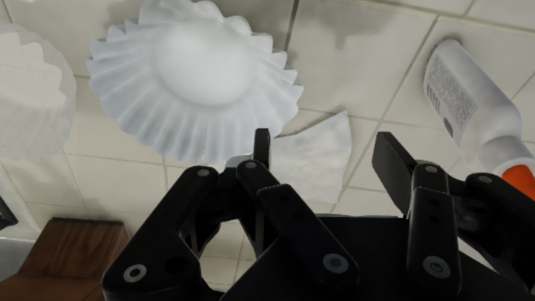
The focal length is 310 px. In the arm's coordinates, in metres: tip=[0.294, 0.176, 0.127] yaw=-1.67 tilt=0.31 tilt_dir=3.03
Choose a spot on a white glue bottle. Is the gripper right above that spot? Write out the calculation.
White glue bottle: pixel (469, 115)
Where the gripper would land: (305, 45)
Offset right in the picture ~ 0.105 m
Offset up in the picture ~ -0.009 m
Picture right, in the arm's axes = (cos(yaw), sin(yaw)) = (cos(-1.67), sin(-1.67)) = (-0.099, -0.995)
Picture up, in the arm's axes = (-sin(yaw), cos(yaw)) = (0.995, -0.099)
Move = offset right * picture right + offset up * picture up = 0.105 * (-0.099, -0.995) + (-0.009) * (0.995, -0.099) = (-0.019, -0.104) m
Goal = tip + move = (0.294, 0.176) + (-0.019, -0.104) = (0.275, 0.072) m
Length of the move = sqrt((-0.019)**2 + (-0.104)**2) = 0.106 m
Lined up (within 0.02 m)? 0.106 >= 0.02, so no
